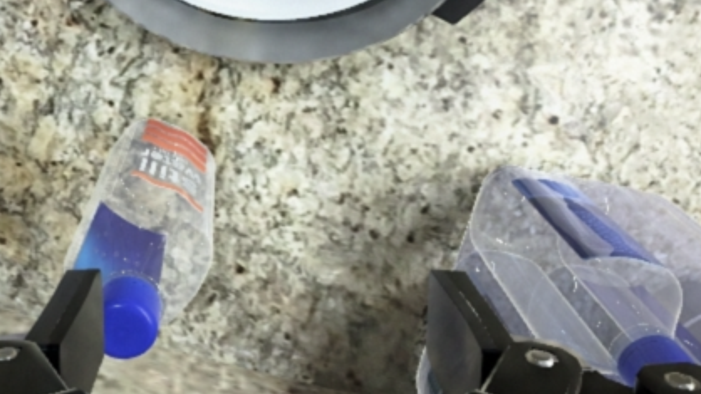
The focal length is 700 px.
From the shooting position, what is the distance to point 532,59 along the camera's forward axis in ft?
1.49

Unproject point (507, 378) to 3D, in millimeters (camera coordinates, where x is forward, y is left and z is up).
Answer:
(115, -23, -27)

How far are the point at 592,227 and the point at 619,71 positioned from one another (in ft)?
0.40

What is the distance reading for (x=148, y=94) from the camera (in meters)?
0.42

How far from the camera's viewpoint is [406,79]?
0.45m

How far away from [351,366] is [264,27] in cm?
26.1

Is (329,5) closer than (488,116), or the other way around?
(329,5)

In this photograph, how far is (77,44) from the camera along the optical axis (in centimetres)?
40.1

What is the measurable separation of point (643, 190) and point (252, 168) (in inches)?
10.33

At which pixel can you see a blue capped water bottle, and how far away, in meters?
(168, 247), 0.315 meters

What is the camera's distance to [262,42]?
40.6 centimetres

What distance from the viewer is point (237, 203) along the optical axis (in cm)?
46.4

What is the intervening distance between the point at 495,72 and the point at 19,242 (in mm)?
331

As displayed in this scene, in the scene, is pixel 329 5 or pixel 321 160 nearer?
pixel 329 5

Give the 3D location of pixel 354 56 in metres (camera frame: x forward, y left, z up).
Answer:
(0.434, -0.002, 0.088)

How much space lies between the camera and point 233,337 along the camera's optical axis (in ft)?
1.67

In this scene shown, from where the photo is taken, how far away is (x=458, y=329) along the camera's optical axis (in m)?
0.15
